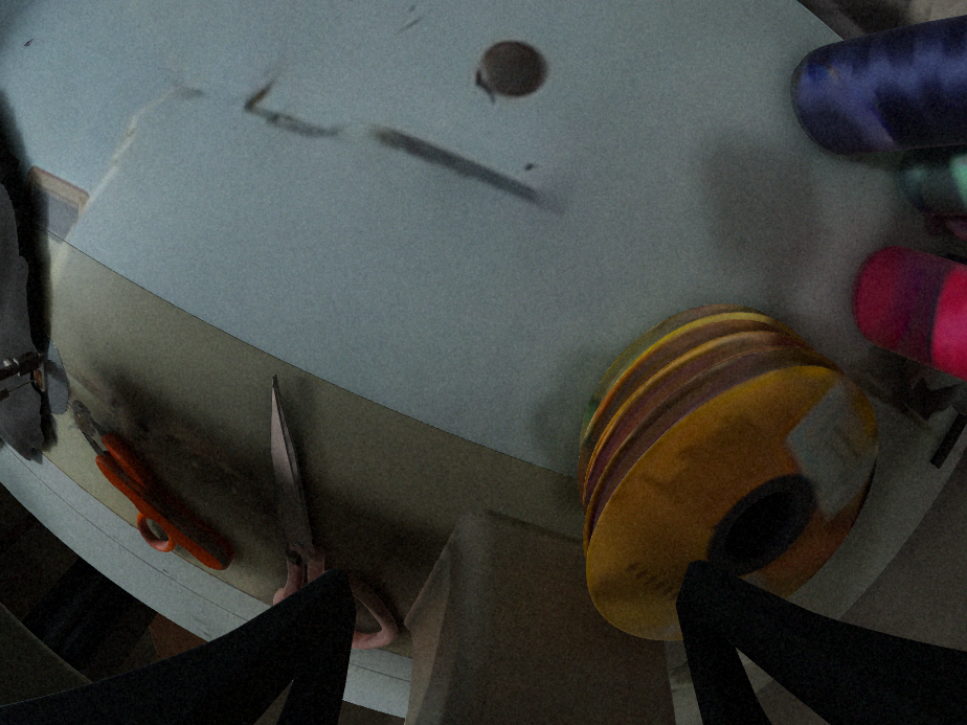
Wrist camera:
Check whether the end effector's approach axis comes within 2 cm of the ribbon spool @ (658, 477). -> No.
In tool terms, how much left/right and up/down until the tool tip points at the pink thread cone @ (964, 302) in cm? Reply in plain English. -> Needs 16.8 cm right and 5.7 cm up to point at the pink thread cone @ (964, 302).
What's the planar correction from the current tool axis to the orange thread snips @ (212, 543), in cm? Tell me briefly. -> Move the gripper 16.3 cm left and 9.2 cm down.
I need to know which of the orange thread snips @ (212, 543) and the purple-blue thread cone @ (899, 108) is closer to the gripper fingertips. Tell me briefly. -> Pretty sure it's the purple-blue thread cone.
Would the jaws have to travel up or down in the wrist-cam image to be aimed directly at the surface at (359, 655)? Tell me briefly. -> Move the hand down.
